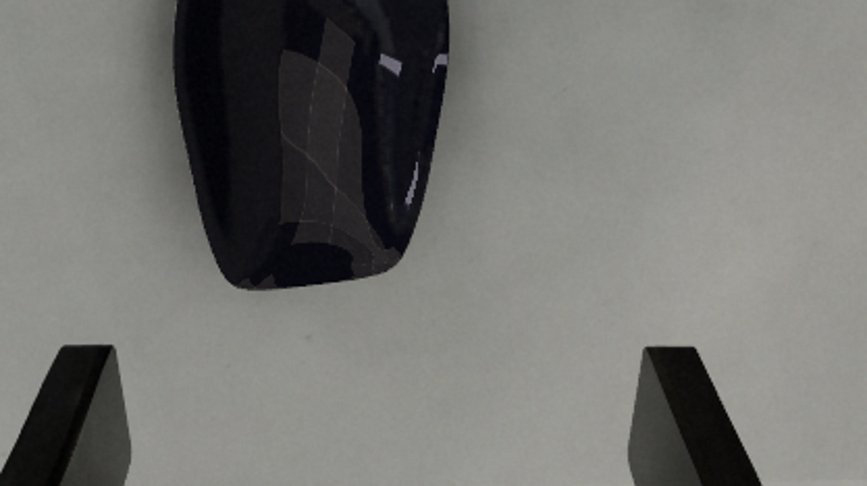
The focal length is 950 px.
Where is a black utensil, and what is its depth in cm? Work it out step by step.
Pixel: (325, 38)
Edge pixels: (172, 56), (449, 56)
Size in the image = 449 - 172 = 277 px
True size: about 5.4 cm
Distance = focal length * true size / size in the image = 950 * 5.4 / 277 = 18.5 cm
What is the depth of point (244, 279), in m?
0.20
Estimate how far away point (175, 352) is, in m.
0.25
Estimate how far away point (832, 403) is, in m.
0.38
